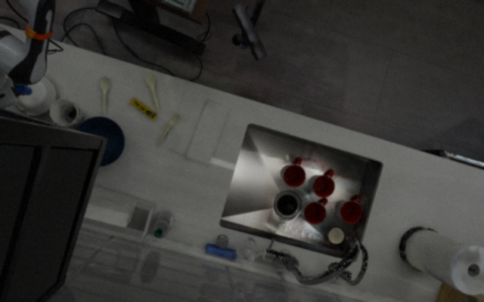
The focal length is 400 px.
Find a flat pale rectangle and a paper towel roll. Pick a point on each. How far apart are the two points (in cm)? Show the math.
Flat pale rectangle: at (203, 130), depth ~ 151.0 cm
Paper towel roll: at (421, 255), depth ~ 144.2 cm
Difference across the image ~ 91.0 cm
Depth difference = 151.0 - 144.2 = 6.8 cm
Distance = sqrt(difference across the image**2 + depth difference**2) = sqrt(91.0**2 + 6.8**2) = 91.3 cm
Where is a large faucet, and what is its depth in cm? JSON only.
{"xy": [325, 275], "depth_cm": 118.0}
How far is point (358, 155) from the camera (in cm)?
161.4
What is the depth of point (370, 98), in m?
2.48
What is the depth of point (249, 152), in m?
1.70
